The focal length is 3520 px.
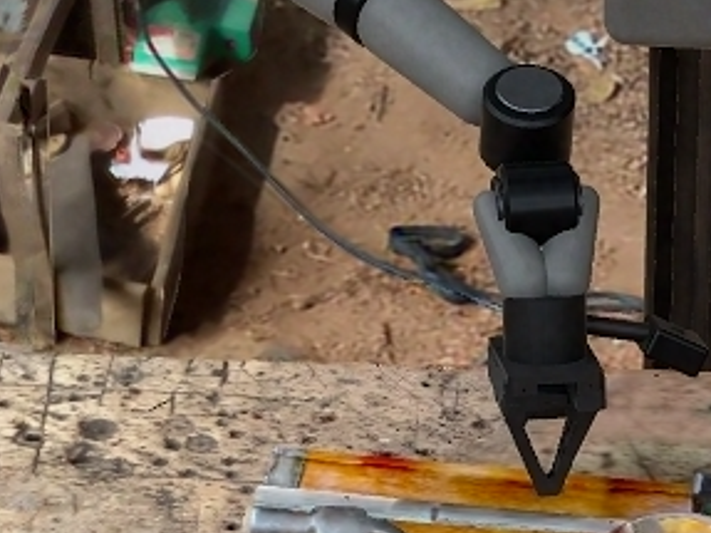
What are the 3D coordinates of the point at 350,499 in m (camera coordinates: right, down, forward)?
(-0.004, 0.166, 2.506)

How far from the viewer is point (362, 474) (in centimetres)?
253.9

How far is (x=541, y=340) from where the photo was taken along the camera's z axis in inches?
92.70

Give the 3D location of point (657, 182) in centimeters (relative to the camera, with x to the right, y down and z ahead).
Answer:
(26.1, -7.3, 303.3)

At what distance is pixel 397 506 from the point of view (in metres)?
2.498

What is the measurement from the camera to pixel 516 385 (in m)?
2.336

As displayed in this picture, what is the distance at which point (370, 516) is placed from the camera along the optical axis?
2.464 metres

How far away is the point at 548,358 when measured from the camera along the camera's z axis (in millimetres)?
2357

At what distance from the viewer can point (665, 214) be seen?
305.3cm

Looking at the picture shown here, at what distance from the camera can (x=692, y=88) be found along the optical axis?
2.989 m

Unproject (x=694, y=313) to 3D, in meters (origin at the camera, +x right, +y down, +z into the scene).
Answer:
(0.301, 0.042, 3.117)

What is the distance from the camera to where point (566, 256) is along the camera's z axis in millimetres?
2359
